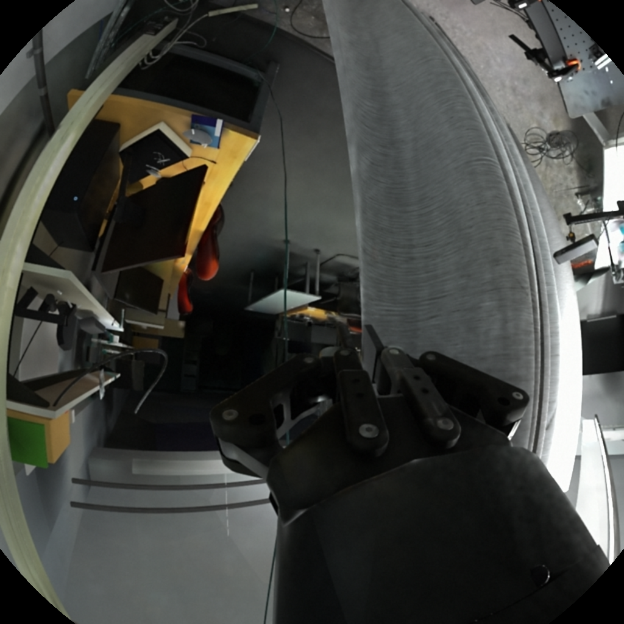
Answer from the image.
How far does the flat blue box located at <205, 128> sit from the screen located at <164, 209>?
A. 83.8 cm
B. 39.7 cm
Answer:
B
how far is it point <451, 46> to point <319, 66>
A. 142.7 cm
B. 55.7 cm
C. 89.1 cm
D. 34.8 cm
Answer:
C
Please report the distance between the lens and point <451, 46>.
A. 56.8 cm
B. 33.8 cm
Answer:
A
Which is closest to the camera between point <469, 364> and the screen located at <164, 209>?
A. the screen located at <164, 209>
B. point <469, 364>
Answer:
B
